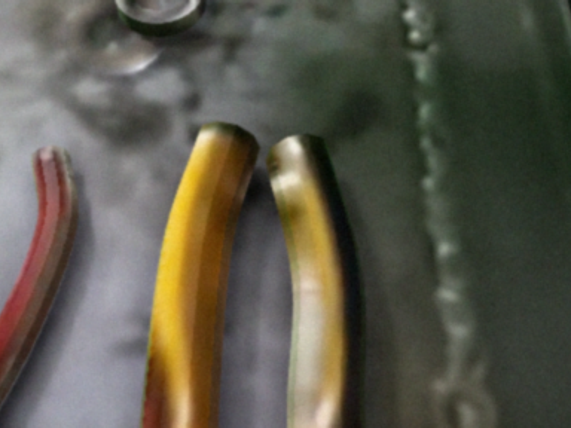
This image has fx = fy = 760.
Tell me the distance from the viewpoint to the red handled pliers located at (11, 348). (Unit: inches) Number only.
6.8
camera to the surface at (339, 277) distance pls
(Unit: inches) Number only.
6.8
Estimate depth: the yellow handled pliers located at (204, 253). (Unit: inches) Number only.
7.0
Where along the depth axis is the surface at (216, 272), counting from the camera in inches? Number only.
7.0
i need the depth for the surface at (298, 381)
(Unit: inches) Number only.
6.5
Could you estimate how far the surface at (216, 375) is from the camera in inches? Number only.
6.6
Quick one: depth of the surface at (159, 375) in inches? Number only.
6.4
